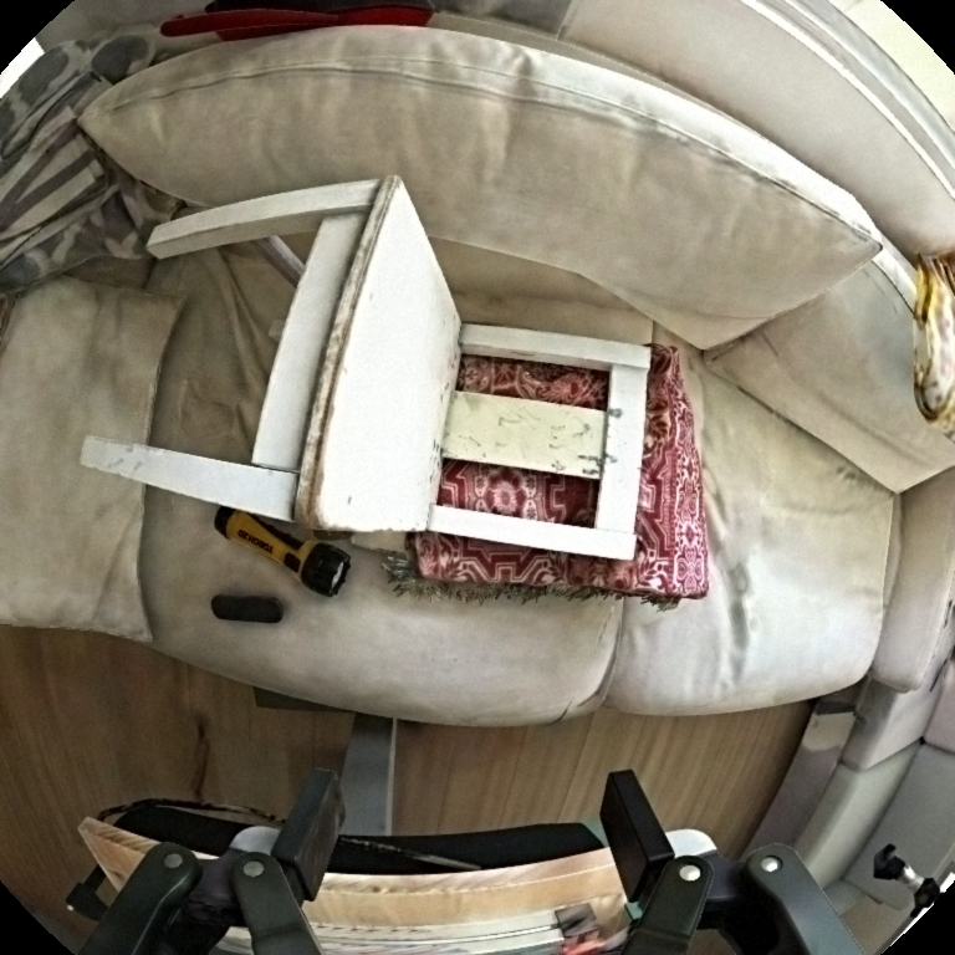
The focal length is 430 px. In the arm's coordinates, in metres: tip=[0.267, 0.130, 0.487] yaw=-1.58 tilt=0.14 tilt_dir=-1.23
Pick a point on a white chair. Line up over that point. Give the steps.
White chair: pixel (374, 458)
Where the gripper would land: (431, 554)
Error right in the picture ≈ -0.048 m
Error up in the picture ≈ 0.110 m
Picture right, in the arm's axes = (cos(yaw), sin(yaw)) = (cos(-1.58), sin(-1.58)) = (-0.009, -1.000)
Picture up, in the arm's axes = (-sin(yaw), cos(yaw)) = (1.000, -0.009)
Move = error right × picture right + error up × picture up = -0.048 × (-0.009, -1.000) + 0.110 × (1.000, -0.009) = (0.110, 0.047) m
Goal = tip + move = (0.267, 0.130) + (0.110, 0.047) = (0.377, 0.177) m
Distance to move = √(0.110² + 0.047²) = 0.120 m
Lined up before moving (within 0.02 m)? 0.120 ≥ 0.02, so no
